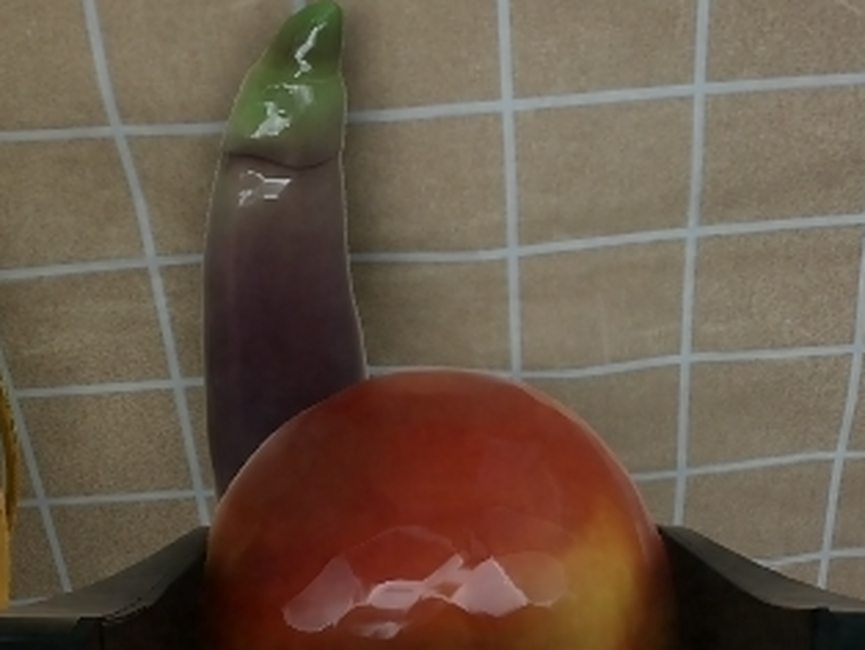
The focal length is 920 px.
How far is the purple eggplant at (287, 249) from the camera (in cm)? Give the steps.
Physical size ≈ 3.3 cm
Edge pixels: (203, 255), (346, 245)
Size in the image = √((346 − 203)² + (255 − 245)²) = 143 px
Distance from the camera = focal length × physical size ÷ size in the image = 920 × 3.3 ÷ 143 = 21.2 cm
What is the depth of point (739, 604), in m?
0.128
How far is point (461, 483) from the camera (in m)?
0.137
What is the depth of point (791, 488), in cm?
27.7
